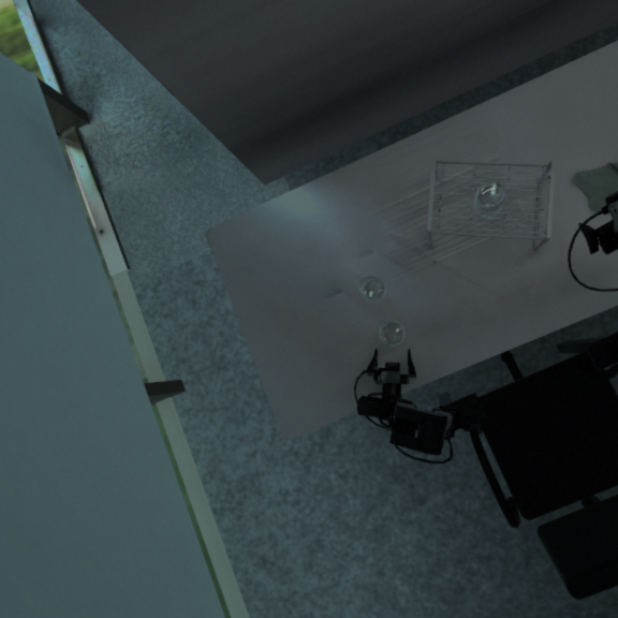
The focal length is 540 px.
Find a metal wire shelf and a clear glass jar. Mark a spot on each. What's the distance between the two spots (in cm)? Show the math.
Metal wire shelf: pixel (430, 208), depth ≈ 152.2 cm
Clear glass jar: pixel (488, 194), depth ≈ 142.0 cm
Offset across the image ≈ 14.2 cm
Depth offset = 152.2 − 142.0 = 10.2 cm
Distance = √(offset across the image² + depth offset²) = √(14.2² + 10.2²) = 17.5 cm
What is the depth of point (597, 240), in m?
1.245
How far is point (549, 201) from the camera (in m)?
1.477
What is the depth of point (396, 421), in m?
1.293
